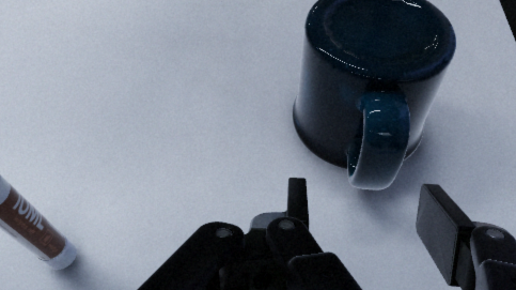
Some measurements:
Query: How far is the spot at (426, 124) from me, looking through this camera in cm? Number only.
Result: 32.0
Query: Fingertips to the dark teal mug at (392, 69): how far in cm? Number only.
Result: 9.2
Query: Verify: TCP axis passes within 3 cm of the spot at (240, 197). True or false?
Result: False
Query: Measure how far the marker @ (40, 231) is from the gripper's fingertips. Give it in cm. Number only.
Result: 17.1
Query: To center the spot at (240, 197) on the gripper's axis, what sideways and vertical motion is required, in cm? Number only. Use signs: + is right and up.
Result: (-6.4, -4.7)
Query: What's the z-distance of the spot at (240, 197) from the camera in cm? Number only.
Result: 27.9
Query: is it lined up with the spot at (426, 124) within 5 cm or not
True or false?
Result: False
